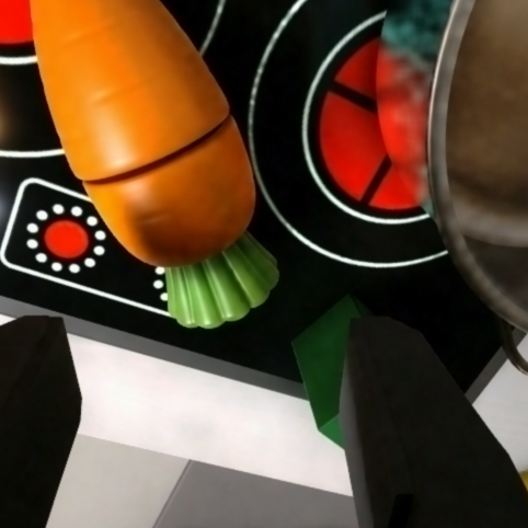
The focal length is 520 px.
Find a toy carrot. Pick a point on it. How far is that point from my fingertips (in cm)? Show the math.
Where the fingertips would meet: at (210, 359), depth ≈ 9.9 cm
Toy carrot: at (118, 104), depth ≈ 9.8 cm
Forward = object depth - fingertip depth = 9.8 - 9.9 = -0.1 cm
Right of the fingertips ≈ -1.7 cm
Down from the fingertips ≈ -4.8 cm
Total distance = sqrt(forward^2 + right^2 + down^2) = sqrt((-0.1)^2 + (-1.7)^2 + (-4.8)^2) = 5.1 cm
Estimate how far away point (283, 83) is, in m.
0.137
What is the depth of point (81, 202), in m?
0.144
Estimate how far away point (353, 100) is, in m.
0.141
